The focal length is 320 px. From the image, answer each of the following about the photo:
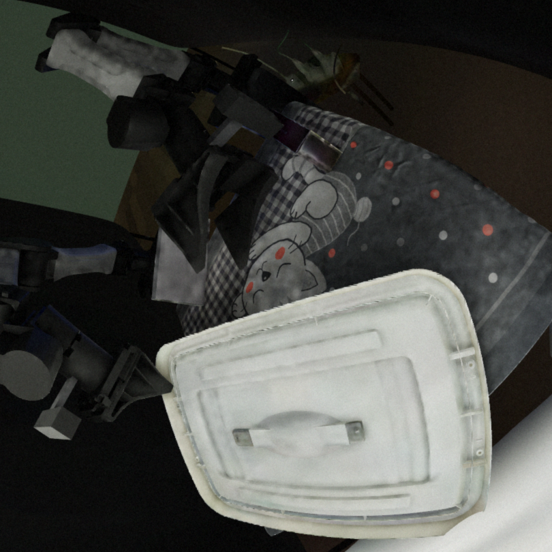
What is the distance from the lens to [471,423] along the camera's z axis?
0.219 metres

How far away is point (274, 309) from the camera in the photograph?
0.305 meters

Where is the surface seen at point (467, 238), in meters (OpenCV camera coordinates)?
(0.180, -0.037, 0.258)

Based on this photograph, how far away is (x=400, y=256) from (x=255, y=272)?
0.234 m

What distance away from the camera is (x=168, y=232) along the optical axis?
310mm

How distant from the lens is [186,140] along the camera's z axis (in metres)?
0.328

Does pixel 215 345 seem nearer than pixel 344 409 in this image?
No

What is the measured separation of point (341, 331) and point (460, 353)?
109 mm

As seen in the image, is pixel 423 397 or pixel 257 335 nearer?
pixel 423 397

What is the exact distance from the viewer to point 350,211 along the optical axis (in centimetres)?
36.8

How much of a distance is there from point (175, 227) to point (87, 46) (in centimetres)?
33.0

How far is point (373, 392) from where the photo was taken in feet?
0.876

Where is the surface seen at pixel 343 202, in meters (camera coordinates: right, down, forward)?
(0.084, -0.090, 0.378)

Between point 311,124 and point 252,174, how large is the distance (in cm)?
15.9

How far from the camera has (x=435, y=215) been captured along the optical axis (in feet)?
0.938

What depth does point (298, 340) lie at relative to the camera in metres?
0.299

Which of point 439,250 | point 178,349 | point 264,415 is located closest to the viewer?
point 439,250

